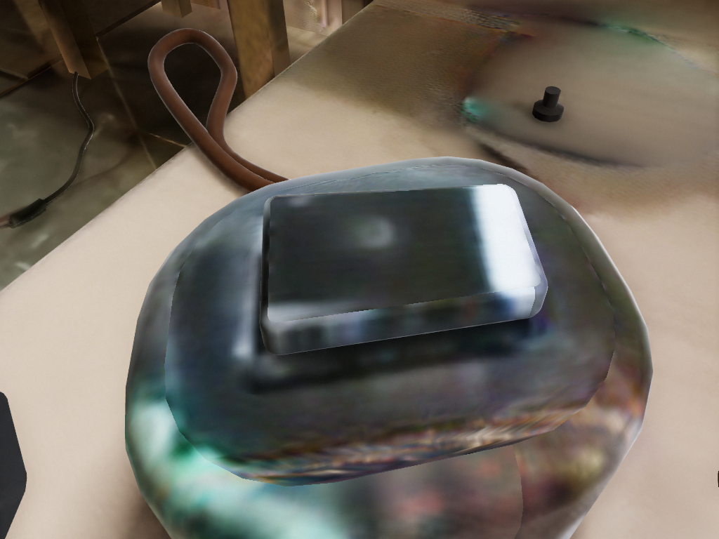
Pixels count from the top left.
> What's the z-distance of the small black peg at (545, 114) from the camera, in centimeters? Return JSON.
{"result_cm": 15.7}
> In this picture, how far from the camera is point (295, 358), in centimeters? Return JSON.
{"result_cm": 6.8}
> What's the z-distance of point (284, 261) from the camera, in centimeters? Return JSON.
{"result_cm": 6.9}
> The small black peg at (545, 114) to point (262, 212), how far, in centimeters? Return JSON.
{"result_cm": 10.0}
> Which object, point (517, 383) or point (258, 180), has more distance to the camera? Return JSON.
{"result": "point (258, 180)"}
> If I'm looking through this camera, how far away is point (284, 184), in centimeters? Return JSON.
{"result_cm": 9.0}
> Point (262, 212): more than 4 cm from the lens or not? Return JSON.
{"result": true}
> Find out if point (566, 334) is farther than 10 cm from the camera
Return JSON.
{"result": false}
